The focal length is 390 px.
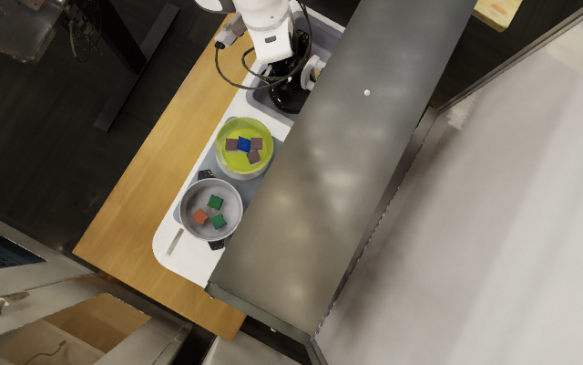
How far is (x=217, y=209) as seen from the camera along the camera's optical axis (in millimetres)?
803

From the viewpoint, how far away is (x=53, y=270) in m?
1.371

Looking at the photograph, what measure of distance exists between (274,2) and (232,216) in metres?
0.422

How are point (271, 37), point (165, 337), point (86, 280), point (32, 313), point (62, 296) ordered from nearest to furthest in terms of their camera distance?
1. point (271, 37)
2. point (32, 313)
3. point (62, 296)
4. point (165, 337)
5. point (86, 280)

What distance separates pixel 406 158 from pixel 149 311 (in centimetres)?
114.6

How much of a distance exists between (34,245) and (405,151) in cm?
148.7

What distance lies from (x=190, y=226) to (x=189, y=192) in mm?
74

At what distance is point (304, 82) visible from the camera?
0.612 metres

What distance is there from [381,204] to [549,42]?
0.743m

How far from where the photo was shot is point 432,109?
5.121ft

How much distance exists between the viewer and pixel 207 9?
2.288 ft

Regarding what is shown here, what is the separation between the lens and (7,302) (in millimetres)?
924

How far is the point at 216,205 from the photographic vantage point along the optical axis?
0.804 m

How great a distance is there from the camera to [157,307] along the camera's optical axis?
1.586 meters

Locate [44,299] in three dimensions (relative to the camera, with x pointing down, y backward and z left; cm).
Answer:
(33.4, -112.1, 70.6)

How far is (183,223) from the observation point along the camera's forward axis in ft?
2.508

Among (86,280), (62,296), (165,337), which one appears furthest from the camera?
(86,280)

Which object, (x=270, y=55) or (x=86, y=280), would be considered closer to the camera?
(x=270, y=55)

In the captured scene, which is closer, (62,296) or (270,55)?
(270,55)

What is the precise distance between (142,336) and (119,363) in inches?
9.42

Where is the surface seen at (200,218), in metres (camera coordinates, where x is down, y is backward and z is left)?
(0.073, -0.797, 0.184)

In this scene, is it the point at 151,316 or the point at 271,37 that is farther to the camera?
the point at 151,316

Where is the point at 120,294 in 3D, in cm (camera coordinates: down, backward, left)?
(42.8, -150.3, 65.4)
